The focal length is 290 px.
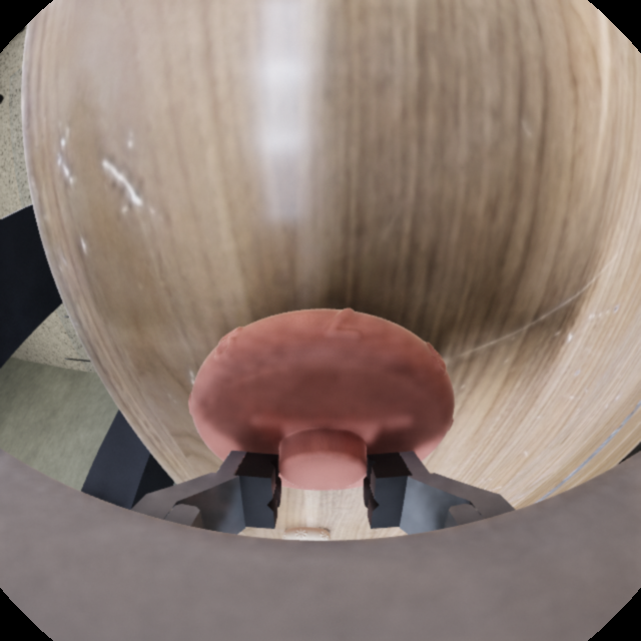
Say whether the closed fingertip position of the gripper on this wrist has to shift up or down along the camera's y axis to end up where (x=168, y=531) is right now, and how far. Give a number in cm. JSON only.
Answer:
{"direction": "up", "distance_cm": 1.8}

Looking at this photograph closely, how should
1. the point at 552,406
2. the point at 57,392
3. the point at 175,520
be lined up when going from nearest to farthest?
the point at 175,520
the point at 552,406
the point at 57,392

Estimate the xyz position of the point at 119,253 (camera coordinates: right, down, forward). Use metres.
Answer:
(-0.070, -0.023, 0.081)

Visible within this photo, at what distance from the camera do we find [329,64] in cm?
5.3

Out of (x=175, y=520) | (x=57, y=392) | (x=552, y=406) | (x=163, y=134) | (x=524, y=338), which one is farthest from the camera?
(x=57, y=392)

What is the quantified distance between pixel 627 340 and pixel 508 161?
6.21 inches

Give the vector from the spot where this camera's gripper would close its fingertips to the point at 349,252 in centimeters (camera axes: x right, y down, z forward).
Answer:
(0.8, -6.8, 0.2)

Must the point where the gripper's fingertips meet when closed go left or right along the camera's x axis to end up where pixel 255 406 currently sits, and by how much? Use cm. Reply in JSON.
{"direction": "left", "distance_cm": 1.7}

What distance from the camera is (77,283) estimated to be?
0.087 meters

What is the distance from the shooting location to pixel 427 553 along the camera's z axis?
2.6 centimetres

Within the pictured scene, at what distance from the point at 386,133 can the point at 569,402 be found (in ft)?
0.646

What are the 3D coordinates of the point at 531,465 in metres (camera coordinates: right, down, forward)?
(0.194, 0.133, 0.191)

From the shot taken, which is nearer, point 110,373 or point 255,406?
point 255,406

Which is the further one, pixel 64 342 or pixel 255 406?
pixel 64 342

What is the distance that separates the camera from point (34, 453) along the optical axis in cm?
84.2

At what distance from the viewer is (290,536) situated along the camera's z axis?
0.778 feet

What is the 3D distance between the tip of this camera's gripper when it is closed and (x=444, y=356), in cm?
6.5

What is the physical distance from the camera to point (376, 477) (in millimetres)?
64

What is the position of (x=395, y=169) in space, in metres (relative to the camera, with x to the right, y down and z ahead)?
(0.020, -0.041, 0.070)

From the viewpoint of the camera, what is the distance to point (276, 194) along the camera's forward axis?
2.91 inches

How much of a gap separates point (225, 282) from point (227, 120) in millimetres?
50

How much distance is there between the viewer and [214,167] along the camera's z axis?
6.8cm

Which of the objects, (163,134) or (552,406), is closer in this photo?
(163,134)

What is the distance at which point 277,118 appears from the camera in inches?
2.42

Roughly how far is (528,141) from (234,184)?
0.091 metres

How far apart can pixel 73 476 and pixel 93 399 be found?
1.599 ft

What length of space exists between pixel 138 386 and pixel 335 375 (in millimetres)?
110
